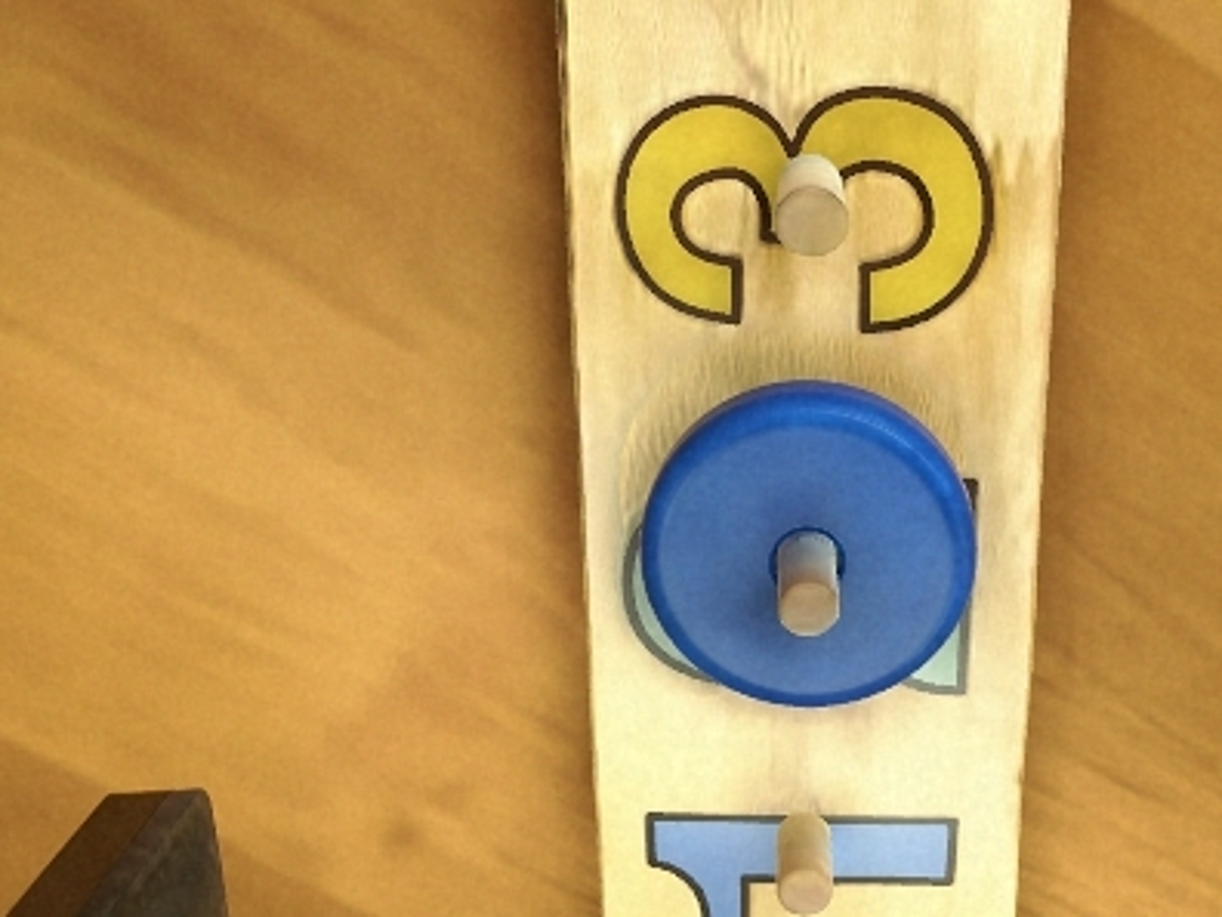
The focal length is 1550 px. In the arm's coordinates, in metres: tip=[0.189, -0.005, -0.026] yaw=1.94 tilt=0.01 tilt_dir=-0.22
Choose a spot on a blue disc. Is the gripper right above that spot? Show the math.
Blue disc: at (924, 566)
Spot straight below the gripper: (794, 627)
Error right in the image: about 0.014 m
Error up in the image: about 0.002 m
Image right, in the arm's axes = (cos(yaw), sin(yaw)) = (cos(1.94), sin(1.94)) = (-0.361, 0.933)
Image up, in the arm's axes = (-sin(yaw), cos(yaw)) = (-0.933, -0.361)
Move = error right * image right + error up * image up = 0.014 * (-0.361, 0.933) + 0.002 * (-0.933, -0.361) = (-0.007, 0.012) m
New position = tip + move = (0.189, -0.005) + (-0.007, 0.012) = (0.182, 0.007) m
Length of the move = sqrt((-0.007)^2 + 0.012^2) = 0.014 m
Lined up (within 0.02 m)? 0.014 < 0.02, so yes
